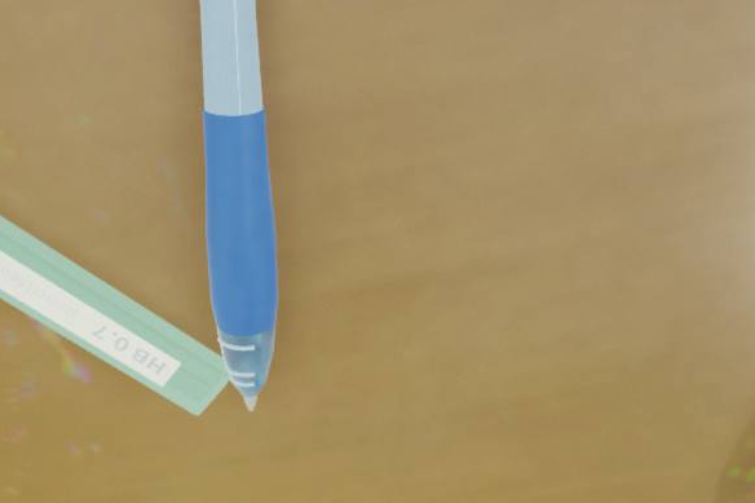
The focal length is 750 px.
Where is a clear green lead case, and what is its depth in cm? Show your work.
Location: (83, 322)
Opposite edges: (28, 314), (64, 256)
Apparent size = √((64 - 28)² + (314 - 256)²) = 68 px
Actual size ≈ 1.2 cm
Distance = focal length × actual size / apparent size = 750 × 1.2 / 68 = 13.2 cm
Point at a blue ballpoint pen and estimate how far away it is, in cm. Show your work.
Location: (241, 148)
Opposite edges: (205, 207), (272, 202)
Apparent size = √((272 - 205)² + (207 - 202)²) = 67 px
Actual size ≈ 1.0 cm
Distance = focal length × actual size / apparent size = 750 × 1.0 / 67 = 11.2 cm
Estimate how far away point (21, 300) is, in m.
0.13
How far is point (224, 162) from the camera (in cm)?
11.3
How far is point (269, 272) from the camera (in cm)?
12.4
